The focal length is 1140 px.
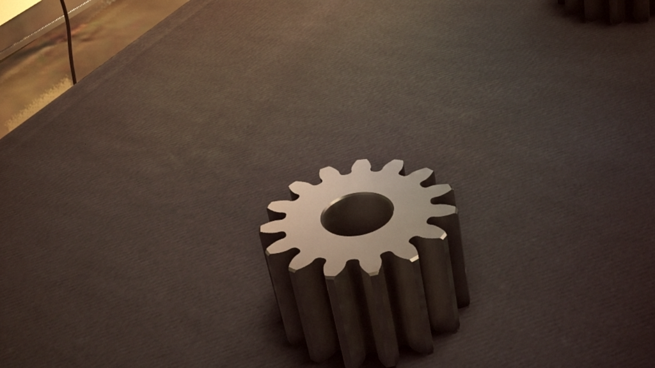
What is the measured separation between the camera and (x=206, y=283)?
271 millimetres

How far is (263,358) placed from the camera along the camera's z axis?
246 millimetres

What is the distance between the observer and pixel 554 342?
234 millimetres

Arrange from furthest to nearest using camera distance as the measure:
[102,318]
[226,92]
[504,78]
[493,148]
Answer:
[226,92], [504,78], [493,148], [102,318]

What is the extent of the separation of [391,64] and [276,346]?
125mm

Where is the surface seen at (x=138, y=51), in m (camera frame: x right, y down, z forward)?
(-0.064, -0.045, 0.386)

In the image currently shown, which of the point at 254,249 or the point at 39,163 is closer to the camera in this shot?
the point at 254,249

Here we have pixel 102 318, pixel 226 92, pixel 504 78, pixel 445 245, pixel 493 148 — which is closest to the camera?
pixel 445 245

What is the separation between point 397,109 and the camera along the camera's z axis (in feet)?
1.06

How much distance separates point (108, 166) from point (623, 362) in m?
0.16

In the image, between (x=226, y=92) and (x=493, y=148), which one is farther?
(x=226, y=92)

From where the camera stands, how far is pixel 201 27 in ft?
1.29

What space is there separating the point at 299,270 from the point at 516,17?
0.528 feet

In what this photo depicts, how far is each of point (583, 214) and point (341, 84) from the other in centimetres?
10.0

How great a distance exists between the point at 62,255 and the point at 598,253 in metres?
0.13

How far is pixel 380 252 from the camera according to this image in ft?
0.75

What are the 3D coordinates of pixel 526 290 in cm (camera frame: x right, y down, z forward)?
(4.4, 2.3, 24.9)

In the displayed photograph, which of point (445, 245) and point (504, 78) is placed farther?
point (504, 78)

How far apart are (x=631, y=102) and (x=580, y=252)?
66 mm

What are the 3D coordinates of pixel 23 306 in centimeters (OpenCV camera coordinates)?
(-7.4, 3.0, 27.6)

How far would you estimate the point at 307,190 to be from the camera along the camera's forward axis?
0.25 m

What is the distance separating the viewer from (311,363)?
242 mm

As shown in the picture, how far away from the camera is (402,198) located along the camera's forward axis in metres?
0.24
